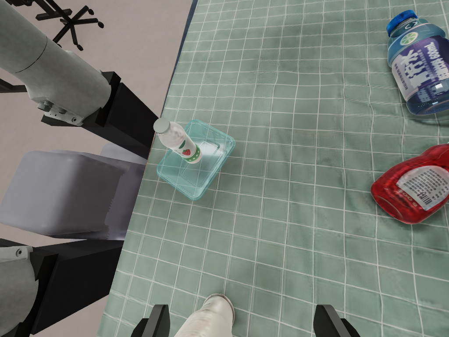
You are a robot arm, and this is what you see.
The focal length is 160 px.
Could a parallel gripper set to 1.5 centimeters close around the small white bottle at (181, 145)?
no
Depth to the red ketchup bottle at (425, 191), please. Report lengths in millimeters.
about 235 millimeters
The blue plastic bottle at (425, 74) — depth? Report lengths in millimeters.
about 267 millimeters
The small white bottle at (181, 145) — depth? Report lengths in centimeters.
about 23 centimeters
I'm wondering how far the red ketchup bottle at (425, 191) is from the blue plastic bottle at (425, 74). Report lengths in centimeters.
about 20 centimeters
